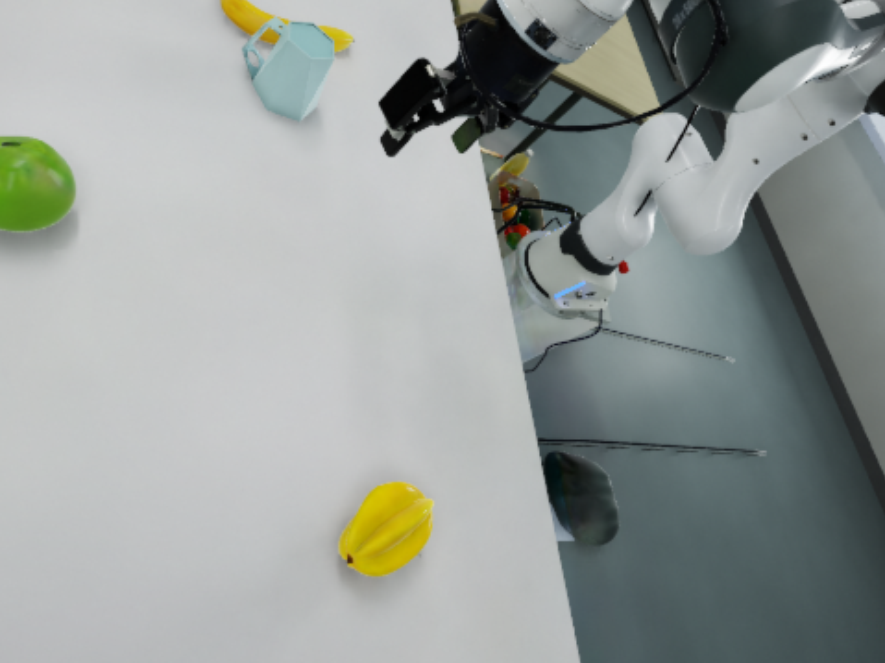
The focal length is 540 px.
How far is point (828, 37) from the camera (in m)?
0.350
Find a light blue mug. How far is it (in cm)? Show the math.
Location: (281, 84)
Endpoints: (266, 110), (300, 22)
Apparent size = sqrt((300 - 266)^2 + (110 - 22)^2) = 94 px
True size ≈ 12.0 cm
Distance from the camera = focal length * true size / apparent size = 540 * 12.0 / 94 = 68.9 cm
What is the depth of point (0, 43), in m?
0.544
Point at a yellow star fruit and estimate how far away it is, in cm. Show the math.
Location: (372, 534)
Endpoints: (362, 572), (417, 487)
Apparent size = sqrt((417 - 362)^2 + (572 - 487)^2) = 101 px
True size ≈ 9.7 cm
Distance from the camera = focal length * true size / apparent size = 540 * 9.7 / 101 = 51.9 cm
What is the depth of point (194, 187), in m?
0.602
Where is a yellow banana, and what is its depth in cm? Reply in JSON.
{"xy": [244, 13], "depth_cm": 72.2}
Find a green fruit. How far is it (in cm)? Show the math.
Location: (10, 180)
Endpoints: (11, 137), (11, 230)
Apparent size = 230 - 137 = 93 px
True size ≈ 7.8 cm
Distance from the camera = focal length * true size / apparent size = 540 * 7.8 / 93 = 45.3 cm
